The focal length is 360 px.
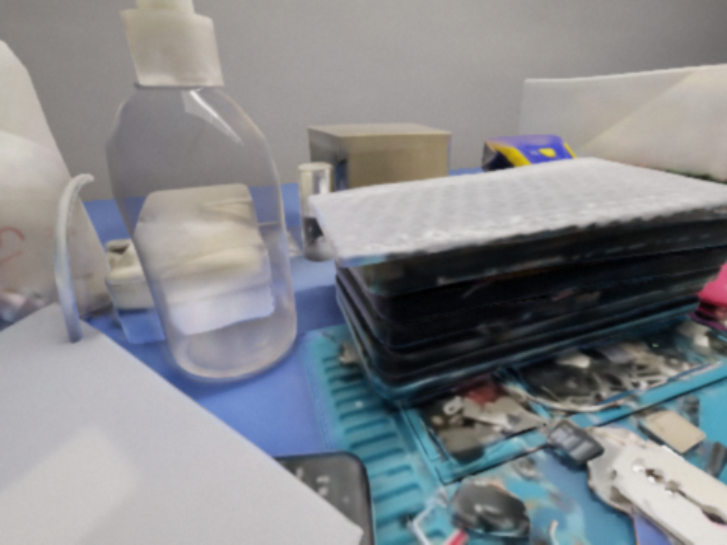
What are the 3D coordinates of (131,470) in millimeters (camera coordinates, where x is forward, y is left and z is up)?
(101, 61, -53)

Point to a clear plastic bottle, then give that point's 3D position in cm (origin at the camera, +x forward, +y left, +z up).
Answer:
(187, 199), at (12.5, 5.8, 2.5)

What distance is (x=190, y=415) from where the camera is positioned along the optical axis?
112 millimetres

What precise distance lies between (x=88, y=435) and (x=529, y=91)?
441 mm

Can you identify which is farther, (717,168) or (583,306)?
(717,168)

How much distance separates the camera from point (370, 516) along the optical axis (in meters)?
0.092

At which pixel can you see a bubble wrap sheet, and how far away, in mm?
(470, 221), 119 mm

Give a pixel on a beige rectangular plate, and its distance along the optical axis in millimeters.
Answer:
(688, 436), 115 millimeters

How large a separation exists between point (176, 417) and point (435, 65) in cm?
48.1

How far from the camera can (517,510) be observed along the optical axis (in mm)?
96

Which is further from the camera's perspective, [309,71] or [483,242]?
[309,71]

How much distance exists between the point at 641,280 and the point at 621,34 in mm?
561

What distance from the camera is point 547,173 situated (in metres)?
0.181

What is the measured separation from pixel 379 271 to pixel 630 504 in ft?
0.318

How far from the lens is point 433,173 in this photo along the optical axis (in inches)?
10.20

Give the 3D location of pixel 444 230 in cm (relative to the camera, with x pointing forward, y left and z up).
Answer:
(11.3, -2.6, 1.3)

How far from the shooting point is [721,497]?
9.1 centimetres

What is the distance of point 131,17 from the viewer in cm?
11.5

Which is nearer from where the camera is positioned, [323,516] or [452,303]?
[323,516]

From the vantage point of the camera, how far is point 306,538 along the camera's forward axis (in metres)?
0.082
